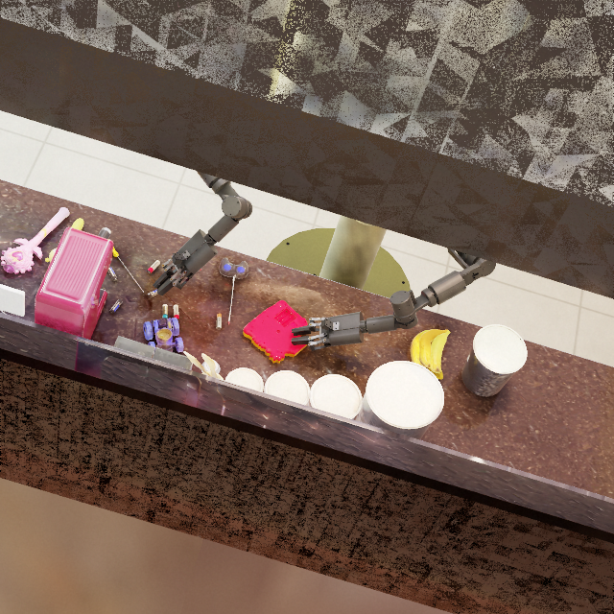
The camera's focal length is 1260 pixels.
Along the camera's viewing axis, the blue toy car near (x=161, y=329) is 3.7 m out.
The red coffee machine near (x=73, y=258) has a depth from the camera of 3.4 m.
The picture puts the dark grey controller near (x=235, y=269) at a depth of 3.9 m.
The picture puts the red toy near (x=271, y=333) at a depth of 3.7 m.
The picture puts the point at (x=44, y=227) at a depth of 3.8 m.
